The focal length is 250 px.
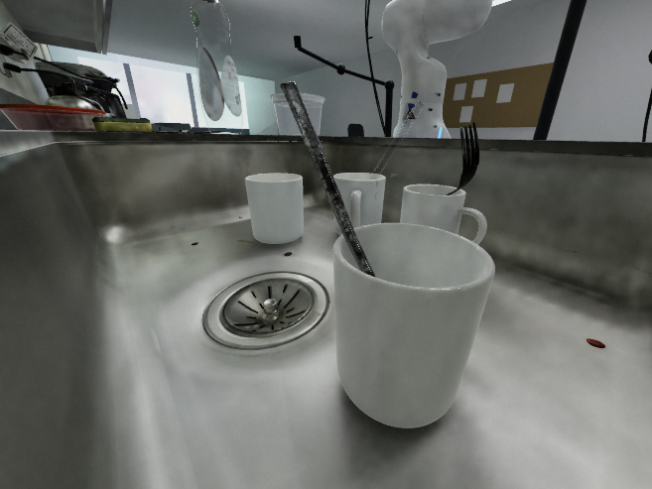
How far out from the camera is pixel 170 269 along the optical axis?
297 mm

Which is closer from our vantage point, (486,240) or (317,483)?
(317,483)

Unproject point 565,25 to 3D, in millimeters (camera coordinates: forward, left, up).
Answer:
(410, -465, 425)

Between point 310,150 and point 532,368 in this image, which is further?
point 532,368

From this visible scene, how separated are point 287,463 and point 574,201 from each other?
0.334 meters

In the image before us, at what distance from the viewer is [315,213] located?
48.7cm

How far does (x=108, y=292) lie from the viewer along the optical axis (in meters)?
0.238

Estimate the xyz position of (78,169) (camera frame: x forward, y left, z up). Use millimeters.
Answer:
(317, 293, 94)

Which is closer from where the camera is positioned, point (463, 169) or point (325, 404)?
point (325, 404)

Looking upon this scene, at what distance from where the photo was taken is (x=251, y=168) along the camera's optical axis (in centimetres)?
45.6

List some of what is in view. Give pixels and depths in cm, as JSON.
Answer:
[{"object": "transparent stick", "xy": [397, 142], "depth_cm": 28.5}, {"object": "white mug", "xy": [423, 314], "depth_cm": 9.4}, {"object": "sink drain strainer", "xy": [240, 310], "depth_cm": 25.5}, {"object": "clear bottle", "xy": [215, 114], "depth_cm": 50.4}]

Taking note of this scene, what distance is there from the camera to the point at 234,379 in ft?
0.547

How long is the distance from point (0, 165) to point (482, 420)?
270mm

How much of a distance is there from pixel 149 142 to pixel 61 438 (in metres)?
0.372

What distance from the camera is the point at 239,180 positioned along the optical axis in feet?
1.478

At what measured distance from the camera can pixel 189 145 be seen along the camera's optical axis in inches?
15.29

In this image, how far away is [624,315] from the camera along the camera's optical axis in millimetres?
197
